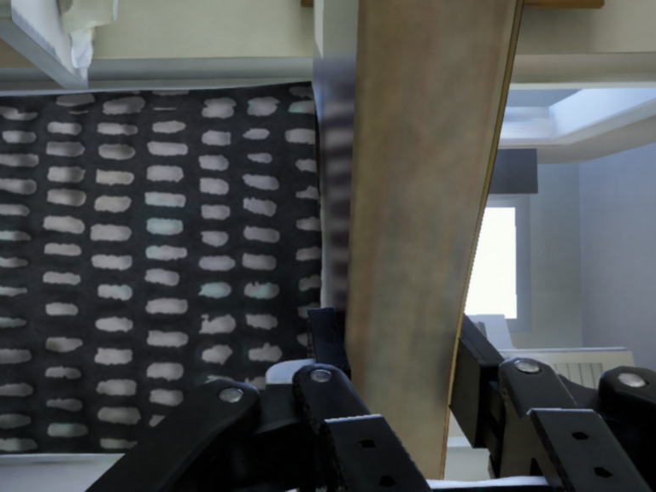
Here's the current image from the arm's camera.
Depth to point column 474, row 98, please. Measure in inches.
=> The camera is 4.8 in from point column 474, row 98.
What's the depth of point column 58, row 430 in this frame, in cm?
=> Roughly 17.7 cm.
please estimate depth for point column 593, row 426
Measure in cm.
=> Point column 593, row 426 sits about 10.1 cm away.
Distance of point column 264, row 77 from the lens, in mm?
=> The camera is 1346 mm from point column 264, row 77.
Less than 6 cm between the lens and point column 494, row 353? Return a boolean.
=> false
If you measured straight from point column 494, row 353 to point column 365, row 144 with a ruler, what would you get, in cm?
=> The distance is about 5.8 cm.
